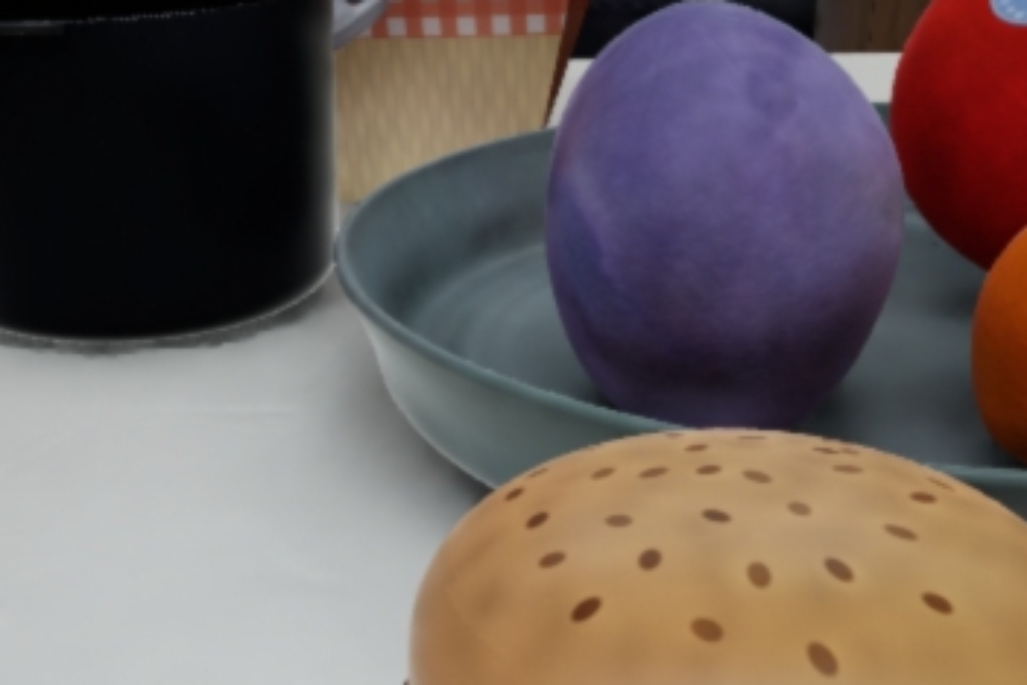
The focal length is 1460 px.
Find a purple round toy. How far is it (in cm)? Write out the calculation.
Location: (776, 194)
Endpoints: (544, 209), (903, 221)
Size in the image = √((903 - 544)² + (221 - 209)²) = 359 px
True size ≈ 6.5 cm
Depth = focal length · true size / size in the image = 1460 · 6.5 / 359 = 26.4 cm
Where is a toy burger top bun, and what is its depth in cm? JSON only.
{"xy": [577, 668], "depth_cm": 11.8}
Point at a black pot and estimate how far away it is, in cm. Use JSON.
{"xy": [86, 188], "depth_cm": 34.3}
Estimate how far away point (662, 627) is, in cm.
11.7
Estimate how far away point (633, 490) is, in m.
0.134
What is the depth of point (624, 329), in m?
0.268
